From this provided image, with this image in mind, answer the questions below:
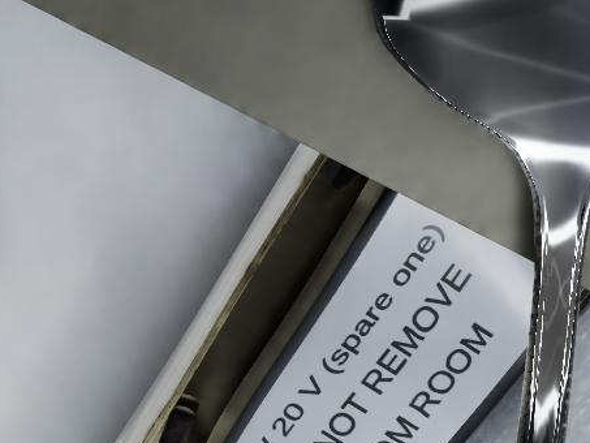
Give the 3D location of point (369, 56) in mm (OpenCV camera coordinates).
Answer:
(8, -19, 143)

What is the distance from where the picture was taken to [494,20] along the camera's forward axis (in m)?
0.14

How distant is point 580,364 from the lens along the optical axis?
24.9cm

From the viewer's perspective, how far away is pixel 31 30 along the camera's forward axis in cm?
27.8

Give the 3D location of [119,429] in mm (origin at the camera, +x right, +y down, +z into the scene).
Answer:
(-43, 51, 308)

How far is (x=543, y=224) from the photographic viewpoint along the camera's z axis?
0.14 meters

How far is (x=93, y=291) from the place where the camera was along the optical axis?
296mm

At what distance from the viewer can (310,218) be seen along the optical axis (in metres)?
0.28

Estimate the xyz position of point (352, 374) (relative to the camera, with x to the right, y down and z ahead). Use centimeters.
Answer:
(1.2, 3.1, 25.4)

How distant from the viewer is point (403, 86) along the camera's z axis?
0.14m

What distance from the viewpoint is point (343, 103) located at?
0.14 metres

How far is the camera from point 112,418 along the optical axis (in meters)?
0.31
